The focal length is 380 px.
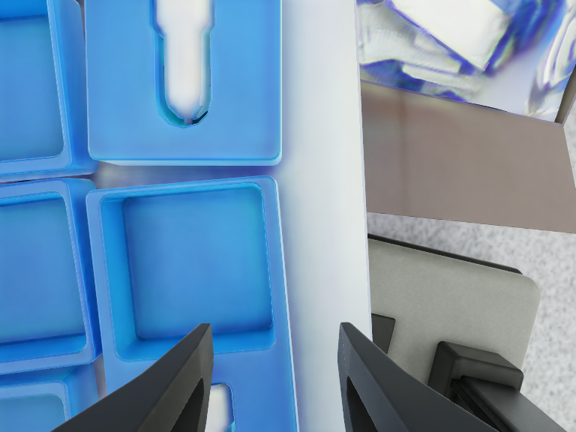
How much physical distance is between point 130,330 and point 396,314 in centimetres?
65.8

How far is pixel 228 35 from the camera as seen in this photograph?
6.13 inches

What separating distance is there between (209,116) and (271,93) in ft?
0.089

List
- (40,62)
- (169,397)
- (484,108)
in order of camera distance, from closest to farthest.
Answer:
(169,397) < (40,62) < (484,108)

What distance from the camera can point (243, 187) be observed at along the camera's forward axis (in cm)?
17.9

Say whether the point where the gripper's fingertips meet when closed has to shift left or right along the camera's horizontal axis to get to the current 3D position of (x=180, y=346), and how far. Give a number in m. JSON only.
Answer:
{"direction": "left", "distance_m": 0.022}

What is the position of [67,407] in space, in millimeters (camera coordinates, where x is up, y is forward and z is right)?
(-81, 163, -94)

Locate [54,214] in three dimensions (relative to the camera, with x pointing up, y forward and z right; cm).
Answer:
(0.1, 18.0, -10.9)

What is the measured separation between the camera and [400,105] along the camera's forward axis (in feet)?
1.976

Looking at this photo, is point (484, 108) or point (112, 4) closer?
point (112, 4)

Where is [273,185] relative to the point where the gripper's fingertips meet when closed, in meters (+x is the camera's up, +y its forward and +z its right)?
(0.049, 0.047, -0.002)

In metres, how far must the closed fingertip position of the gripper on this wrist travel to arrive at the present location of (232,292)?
0.074

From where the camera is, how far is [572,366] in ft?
3.146

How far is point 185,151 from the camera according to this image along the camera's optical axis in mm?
158

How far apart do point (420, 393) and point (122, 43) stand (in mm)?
161

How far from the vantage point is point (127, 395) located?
2.63 inches

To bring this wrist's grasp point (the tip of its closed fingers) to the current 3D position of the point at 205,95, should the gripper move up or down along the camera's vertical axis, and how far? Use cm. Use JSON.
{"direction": "up", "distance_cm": 8.7}

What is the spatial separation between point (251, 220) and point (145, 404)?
0.120 metres

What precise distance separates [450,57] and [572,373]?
87.2 cm

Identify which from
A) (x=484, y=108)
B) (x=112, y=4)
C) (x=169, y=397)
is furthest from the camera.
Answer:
(x=484, y=108)

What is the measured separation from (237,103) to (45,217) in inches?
4.19

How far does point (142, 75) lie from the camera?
0.156 metres

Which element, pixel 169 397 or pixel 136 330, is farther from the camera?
pixel 136 330

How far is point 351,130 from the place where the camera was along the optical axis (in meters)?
0.181

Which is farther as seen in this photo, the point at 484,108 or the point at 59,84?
the point at 484,108

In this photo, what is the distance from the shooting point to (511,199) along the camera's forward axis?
22.71 inches

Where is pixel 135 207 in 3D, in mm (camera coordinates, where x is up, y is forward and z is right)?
(4, 180, -71)
